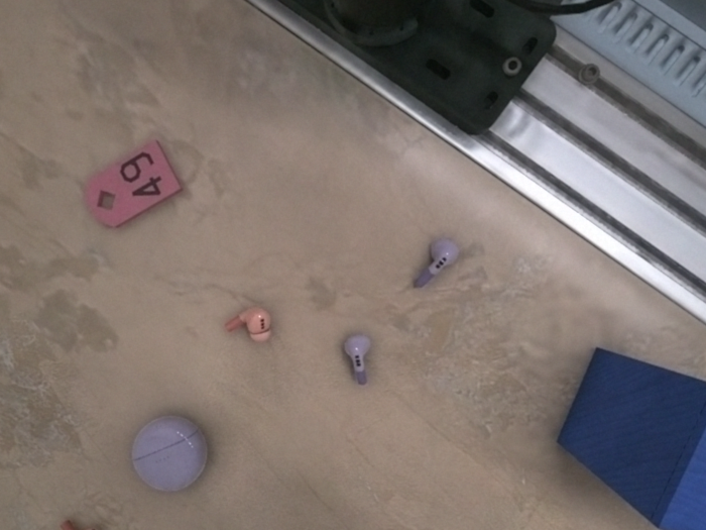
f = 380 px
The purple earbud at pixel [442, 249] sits 23.9 cm from the camera.
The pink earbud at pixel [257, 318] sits 23.3 cm from the camera.
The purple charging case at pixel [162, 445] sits 22.6 cm from the camera.
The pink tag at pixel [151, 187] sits 24.7 cm from the camera.
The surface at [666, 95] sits 25.6 cm from the camera.
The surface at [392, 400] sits 24.8 cm from the camera.
